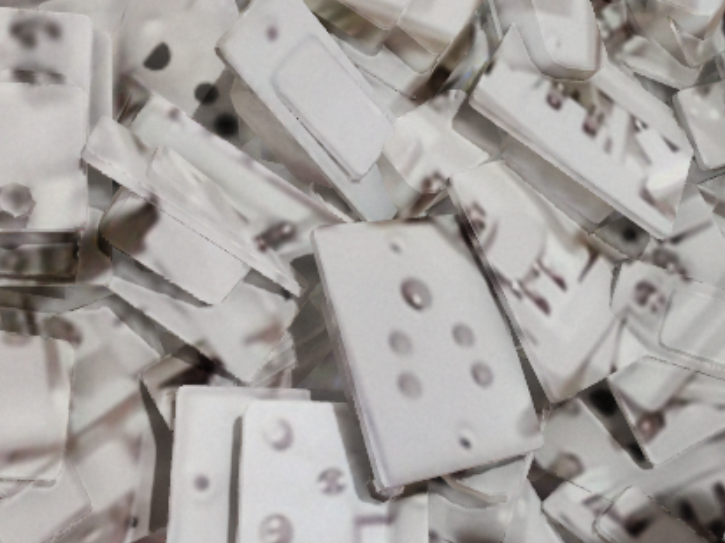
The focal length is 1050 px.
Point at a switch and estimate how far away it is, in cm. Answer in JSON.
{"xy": [304, 88], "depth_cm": 22.7}
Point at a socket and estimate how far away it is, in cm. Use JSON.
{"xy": [385, 283], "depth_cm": 22.6}
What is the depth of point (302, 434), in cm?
22.3
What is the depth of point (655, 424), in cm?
25.3
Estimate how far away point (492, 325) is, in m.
0.237
